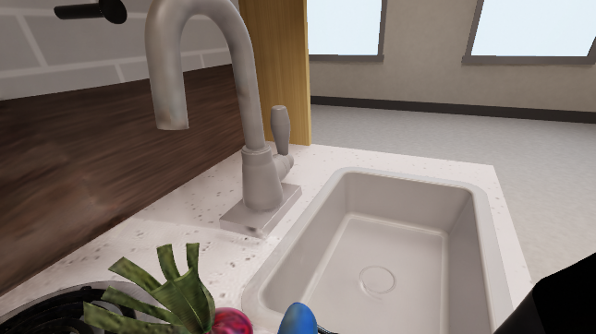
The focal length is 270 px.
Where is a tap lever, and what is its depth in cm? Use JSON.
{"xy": [277, 112], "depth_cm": 28.8}
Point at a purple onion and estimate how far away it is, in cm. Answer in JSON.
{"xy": [186, 294], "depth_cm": 11.6}
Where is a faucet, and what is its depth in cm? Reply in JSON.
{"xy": [173, 102], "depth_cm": 16.7}
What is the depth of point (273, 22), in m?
0.39
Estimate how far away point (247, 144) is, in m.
0.26
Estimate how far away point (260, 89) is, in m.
0.45
